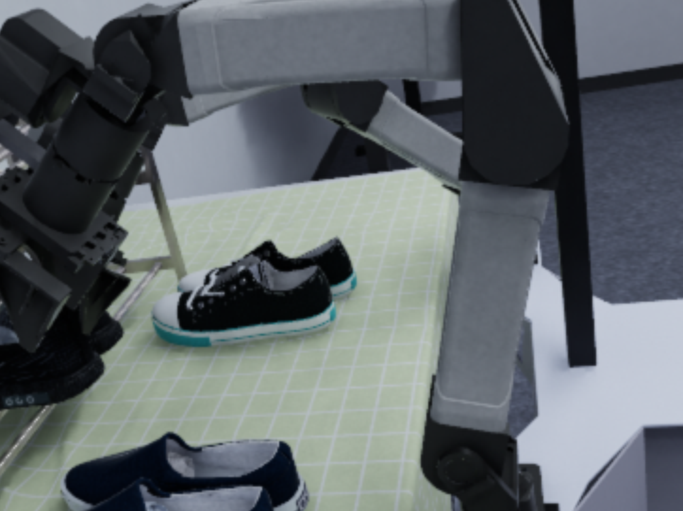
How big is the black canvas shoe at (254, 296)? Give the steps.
Real size ≈ 25.7 cm
Edges: (152, 310), (329, 287)
Apparent size = sqrt((329 - 152)^2 + (310 - 287)^2) = 178 px
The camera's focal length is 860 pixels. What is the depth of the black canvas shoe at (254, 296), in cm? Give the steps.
Distance = focal length * real size / apparent size = 860 * 25.7 / 178 = 124.2 cm
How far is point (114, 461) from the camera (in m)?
0.870
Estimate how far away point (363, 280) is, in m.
1.278
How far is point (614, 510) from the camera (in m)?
0.825
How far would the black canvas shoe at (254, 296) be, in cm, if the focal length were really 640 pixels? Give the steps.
Distance = focal length * real size / apparent size = 640 * 25.7 / 178 = 92.4 cm
